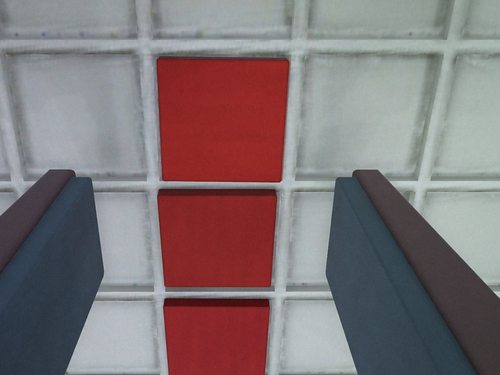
Q1. Is the spot at pixel (411,203) right of the gripper or left of it?
A1. right

Q2. Estimate the vertical offset, in the gripper's own frame, from the end-effector axis to the spot at pixel (315,358). I need it in centimeters. Round it. Just the number. Use signs: + is up.
A2. -5

Q3. Find the offset of the spot at pixel (80,162) from the fingertip point, expressed in the gripper frame. I need it in centimeters. Round it. Just the number. Positive means right and up and forward.
A3. [-3, 0, 3]

